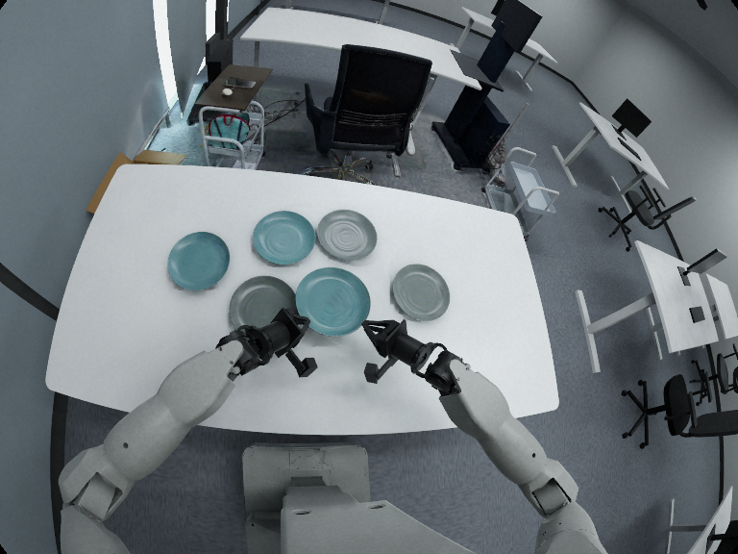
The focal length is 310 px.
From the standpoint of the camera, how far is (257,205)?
36.04 inches

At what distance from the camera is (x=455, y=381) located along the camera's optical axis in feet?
1.821

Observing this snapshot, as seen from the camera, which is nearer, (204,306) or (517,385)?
(204,306)

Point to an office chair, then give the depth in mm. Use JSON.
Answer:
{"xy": [368, 73], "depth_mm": 1144}

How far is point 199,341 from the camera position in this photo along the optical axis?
27.45 inches

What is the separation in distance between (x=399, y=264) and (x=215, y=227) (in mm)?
567

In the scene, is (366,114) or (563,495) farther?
(366,114)

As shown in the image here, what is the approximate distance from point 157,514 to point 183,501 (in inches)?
6.71

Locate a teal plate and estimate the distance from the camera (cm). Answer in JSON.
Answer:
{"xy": [339, 314], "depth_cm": 75.8}

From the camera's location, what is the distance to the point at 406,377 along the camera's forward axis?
80.2 centimetres

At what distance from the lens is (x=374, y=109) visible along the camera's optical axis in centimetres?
137.0

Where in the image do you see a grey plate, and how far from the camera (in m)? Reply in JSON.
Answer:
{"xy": [359, 233], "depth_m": 0.961}

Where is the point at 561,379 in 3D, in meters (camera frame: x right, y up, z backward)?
(1.344, -0.714, -1.825)

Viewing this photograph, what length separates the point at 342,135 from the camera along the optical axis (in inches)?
58.76

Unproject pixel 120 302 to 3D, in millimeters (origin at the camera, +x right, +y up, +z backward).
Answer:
(-678, -70, -669)

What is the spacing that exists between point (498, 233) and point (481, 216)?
0.297 feet

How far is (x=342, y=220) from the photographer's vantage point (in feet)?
3.168

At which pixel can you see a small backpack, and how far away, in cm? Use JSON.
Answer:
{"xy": [228, 129], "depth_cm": 138.0}

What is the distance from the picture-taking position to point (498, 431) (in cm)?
53.1

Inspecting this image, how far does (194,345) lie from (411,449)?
3.921 ft

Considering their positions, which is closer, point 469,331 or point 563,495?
point 563,495
